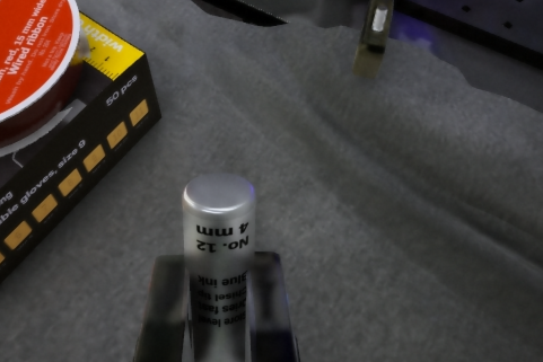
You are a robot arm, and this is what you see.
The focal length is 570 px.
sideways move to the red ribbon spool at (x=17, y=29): 9.2 cm to the left
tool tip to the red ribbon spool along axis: 15.8 cm
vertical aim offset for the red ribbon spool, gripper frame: 2.2 cm up
